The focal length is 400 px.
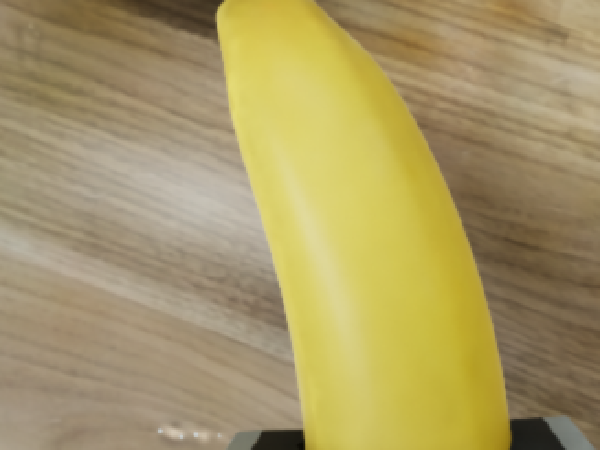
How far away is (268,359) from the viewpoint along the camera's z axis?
17.5cm

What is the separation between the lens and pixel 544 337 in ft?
0.48

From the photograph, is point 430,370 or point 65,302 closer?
point 430,370

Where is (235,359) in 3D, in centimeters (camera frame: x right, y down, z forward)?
(-2.2, 5.4, 17.8)

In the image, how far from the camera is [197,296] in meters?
0.18

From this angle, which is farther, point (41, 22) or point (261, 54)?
point (41, 22)

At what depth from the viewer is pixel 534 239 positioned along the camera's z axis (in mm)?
146

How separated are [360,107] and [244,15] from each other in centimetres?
2.5

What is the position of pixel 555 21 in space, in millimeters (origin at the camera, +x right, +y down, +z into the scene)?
(106, -85, 141)

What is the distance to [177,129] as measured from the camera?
18.2cm

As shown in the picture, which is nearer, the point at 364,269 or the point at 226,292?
the point at 364,269

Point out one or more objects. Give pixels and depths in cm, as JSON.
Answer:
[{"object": "banana", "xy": [411, 432], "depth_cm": 5.5}]

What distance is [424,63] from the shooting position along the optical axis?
0.15 metres

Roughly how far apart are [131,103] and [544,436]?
186 mm

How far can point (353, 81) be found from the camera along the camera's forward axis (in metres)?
0.06

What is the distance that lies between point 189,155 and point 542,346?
0.544 feet

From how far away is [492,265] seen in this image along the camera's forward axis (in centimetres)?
15.1

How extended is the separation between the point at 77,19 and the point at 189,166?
0.08 metres
